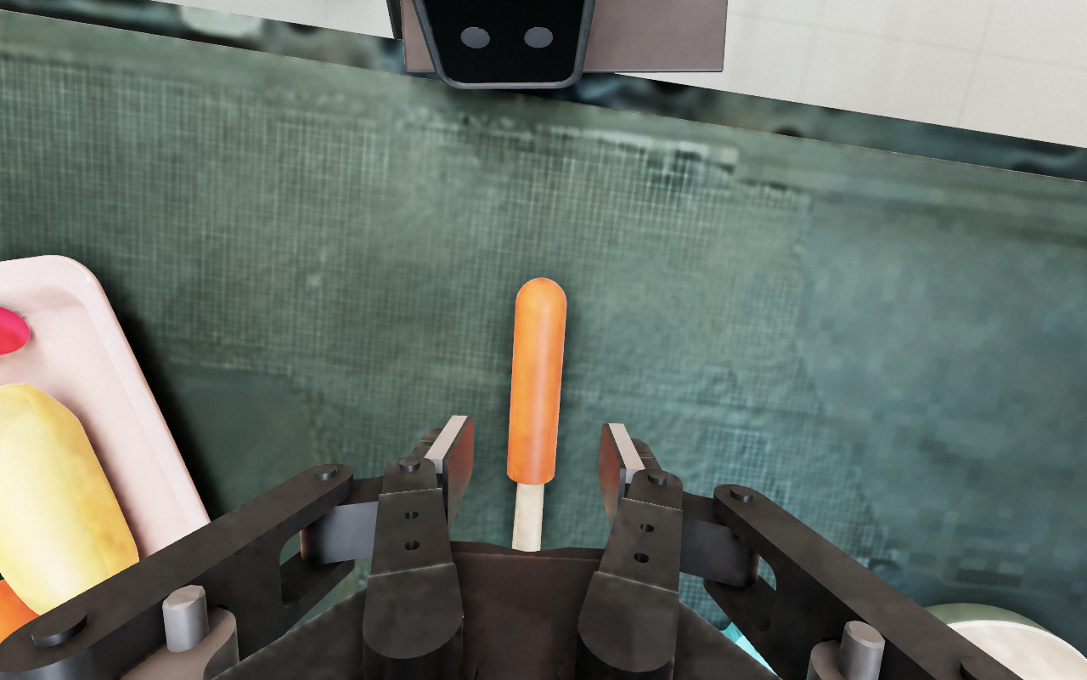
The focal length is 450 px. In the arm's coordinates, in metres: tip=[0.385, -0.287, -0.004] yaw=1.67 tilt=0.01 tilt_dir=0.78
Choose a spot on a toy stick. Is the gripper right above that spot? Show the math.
Toy stick: pixel (540, 337)
Spot straight below the gripper: (537, 436)
Error right in the image ≈ 0.000 m
Error up in the image ≈ 0.037 m
Image right, in the arm's axes = (cos(yaw), sin(yaw)) = (cos(1.67), sin(1.67)) = (-0.099, 0.995)
Image up, in the arm's axes = (-sin(yaw), cos(yaw)) = (-0.995, -0.099)
Move = error right · image right + error up · image up = 0.000 · (-0.099, 0.995) + 0.037 · (-0.995, -0.099) = (-0.037, -0.004) m
Goal = tip + move = (0.385, -0.287) + (-0.037, -0.004) = (0.348, -0.291) m
Length of the move = √((-0.037)² + (-0.004)²) = 0.037 m
Lined up (within 0.02 m)? 0.037 ≥ 0.02, so no
